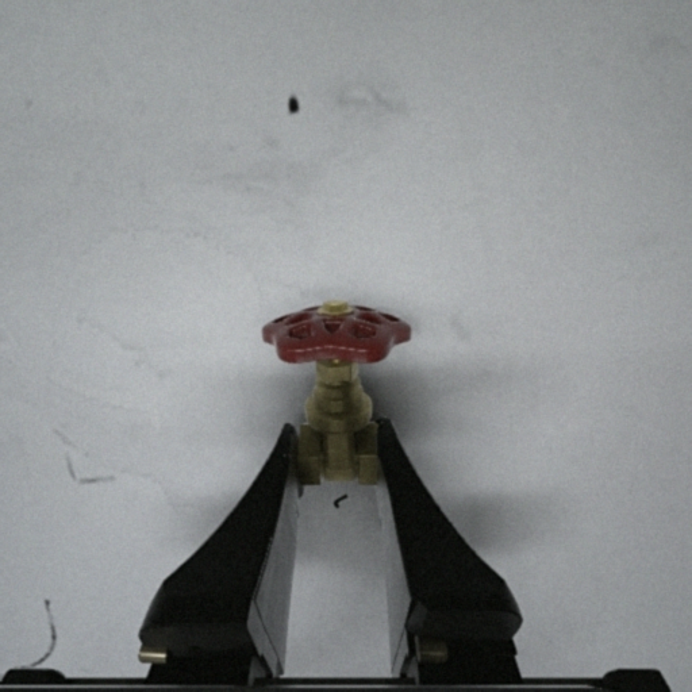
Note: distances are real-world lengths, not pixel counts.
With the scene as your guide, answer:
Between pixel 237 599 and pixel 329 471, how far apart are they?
5.9cm

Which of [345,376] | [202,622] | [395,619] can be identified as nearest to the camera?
[202,622]

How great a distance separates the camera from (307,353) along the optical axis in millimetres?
98

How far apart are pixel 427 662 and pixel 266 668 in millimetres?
40

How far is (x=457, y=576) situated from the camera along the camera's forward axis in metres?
0.076

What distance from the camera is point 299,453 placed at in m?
0.125

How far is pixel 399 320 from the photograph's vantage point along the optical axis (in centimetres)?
11.7

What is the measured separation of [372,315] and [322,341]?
0.079 feet

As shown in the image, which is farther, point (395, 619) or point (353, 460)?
point (353, 460)

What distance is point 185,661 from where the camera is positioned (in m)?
0.076

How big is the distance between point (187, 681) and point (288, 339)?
82mm

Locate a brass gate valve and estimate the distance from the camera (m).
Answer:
(326,439), 0.122 m

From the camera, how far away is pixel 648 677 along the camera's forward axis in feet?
0.240

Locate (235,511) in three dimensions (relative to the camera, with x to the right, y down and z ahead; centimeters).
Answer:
(-3.2, 4.7, 9.6)

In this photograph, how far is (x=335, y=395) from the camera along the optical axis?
0.392 ft

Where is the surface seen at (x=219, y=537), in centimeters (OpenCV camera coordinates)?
(-3.3, 5.0, 8.8)

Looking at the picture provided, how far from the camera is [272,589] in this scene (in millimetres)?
87

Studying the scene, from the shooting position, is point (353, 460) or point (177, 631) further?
point (353, 460)
